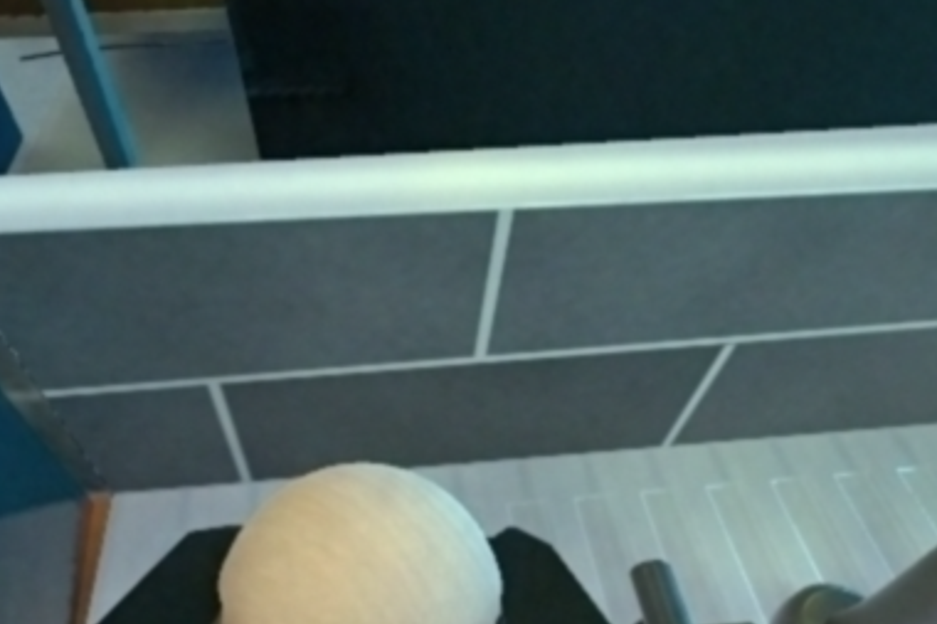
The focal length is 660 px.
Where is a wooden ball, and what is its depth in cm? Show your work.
Location: (385, 570)
Endpoints: (221, 604), (500, 604)
Size in pixels = 500 − 221 = 279 px
Physical size ≈ 3.7 cm
Depth = focal length × physical size ÷ size in pixels = 660 × 3.7 ÷ 279 = 8.8 cm
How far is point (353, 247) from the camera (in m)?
0.116
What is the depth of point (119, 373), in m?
0.136
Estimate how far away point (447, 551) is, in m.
0.087
